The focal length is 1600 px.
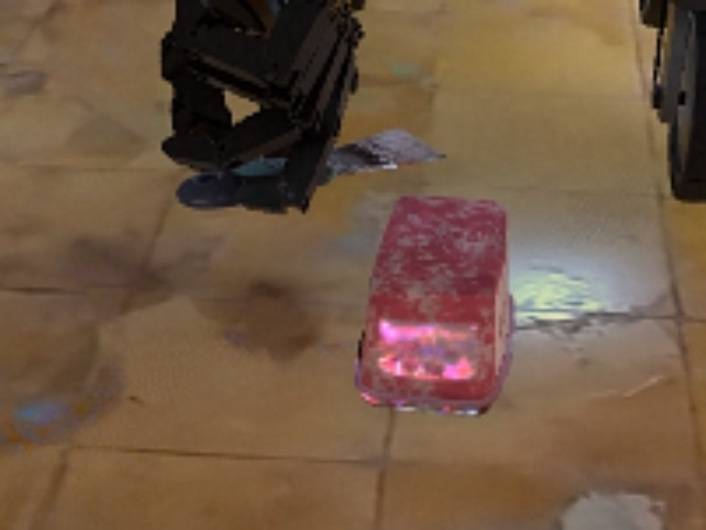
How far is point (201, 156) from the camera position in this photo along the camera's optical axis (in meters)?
0.989

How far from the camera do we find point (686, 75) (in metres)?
1.314

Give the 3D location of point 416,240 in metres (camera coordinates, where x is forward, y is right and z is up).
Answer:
(1.092, 0.043, 0.017)

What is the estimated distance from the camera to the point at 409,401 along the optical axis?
1057 millimetres

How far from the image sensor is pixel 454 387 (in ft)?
3.453

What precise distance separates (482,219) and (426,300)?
11.2 centimetres

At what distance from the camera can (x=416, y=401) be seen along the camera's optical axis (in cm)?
105.6

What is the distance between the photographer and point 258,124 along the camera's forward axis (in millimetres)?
986

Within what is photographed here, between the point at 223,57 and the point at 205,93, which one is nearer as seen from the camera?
the point at 223,57

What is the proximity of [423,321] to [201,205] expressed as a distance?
15.9 cm

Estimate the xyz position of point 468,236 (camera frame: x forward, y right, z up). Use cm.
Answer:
(109.5, 8.0, 1.9)

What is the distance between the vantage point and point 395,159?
1104mm

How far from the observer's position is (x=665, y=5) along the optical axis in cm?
127.4

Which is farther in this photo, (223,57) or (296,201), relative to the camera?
(296,201)

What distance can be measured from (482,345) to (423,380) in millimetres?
48

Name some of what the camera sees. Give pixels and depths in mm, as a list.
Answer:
- putty knife [370,149]: 1116 mm

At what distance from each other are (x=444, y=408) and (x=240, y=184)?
20.0cm
